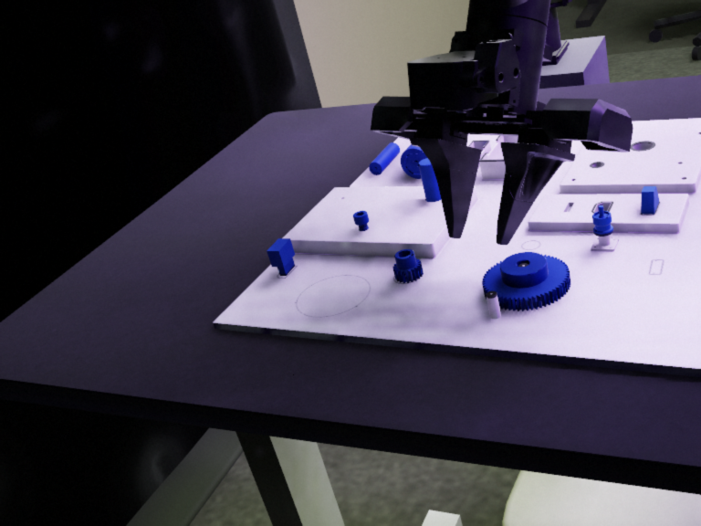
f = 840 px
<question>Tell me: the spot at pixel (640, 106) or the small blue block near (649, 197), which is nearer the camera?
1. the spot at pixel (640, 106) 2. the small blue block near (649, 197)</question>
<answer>2. the small blue block near (649, 197)</answer>
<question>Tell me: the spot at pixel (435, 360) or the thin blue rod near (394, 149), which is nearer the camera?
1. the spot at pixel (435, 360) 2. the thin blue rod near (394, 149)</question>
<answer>1. the spot at pixel (435, 360)</answer>
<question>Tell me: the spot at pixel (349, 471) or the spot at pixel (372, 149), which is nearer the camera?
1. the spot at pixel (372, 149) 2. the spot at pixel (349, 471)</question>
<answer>1. the spot at pixel (372, 149)</answer>
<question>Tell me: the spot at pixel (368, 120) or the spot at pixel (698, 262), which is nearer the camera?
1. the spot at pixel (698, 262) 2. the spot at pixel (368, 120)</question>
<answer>1. the spot at pixel (698, 262)</answer>
